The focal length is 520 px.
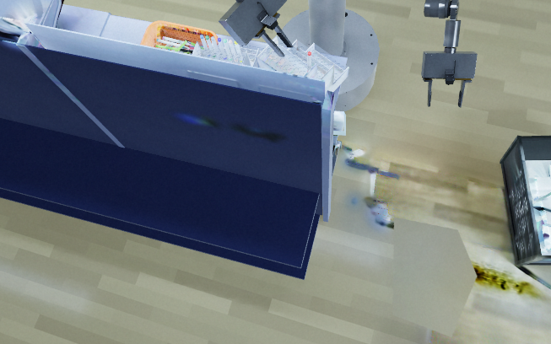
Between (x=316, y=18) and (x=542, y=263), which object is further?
(x=542, y=263)

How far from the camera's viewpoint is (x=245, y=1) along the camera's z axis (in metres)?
1.270

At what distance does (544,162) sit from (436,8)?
117.7 centimetres

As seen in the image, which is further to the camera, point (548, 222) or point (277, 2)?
point (548, 222)

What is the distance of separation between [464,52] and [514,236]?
110.0cm

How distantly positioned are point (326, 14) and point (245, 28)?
0.964m

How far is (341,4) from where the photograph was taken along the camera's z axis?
2132 mm

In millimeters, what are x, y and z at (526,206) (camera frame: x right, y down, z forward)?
(1074, 149, 2280)

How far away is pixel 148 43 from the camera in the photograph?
177.5 cm

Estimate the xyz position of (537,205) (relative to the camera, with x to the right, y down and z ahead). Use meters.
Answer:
(1.132, 0.143, 2.312)

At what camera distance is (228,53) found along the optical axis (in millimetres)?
1472

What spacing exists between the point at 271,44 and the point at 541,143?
1594 mm

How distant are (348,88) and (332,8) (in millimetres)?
473

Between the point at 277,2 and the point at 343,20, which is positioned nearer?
the point at 277,2

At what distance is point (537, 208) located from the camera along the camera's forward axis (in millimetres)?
2318

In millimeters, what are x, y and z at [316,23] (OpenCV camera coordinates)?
(178, -642, 2241)

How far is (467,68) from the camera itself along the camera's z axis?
173.3cm

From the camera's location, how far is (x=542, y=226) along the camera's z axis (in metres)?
2.311

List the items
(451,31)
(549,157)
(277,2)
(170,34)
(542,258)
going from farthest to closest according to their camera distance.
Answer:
(549,157) → (542,258) → (170,34) → (451,31) → (277,2)

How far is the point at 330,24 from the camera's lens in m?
2.230

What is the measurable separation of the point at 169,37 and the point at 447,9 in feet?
3.086

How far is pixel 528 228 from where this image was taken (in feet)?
7.463

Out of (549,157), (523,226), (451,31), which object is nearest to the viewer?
(451,31)
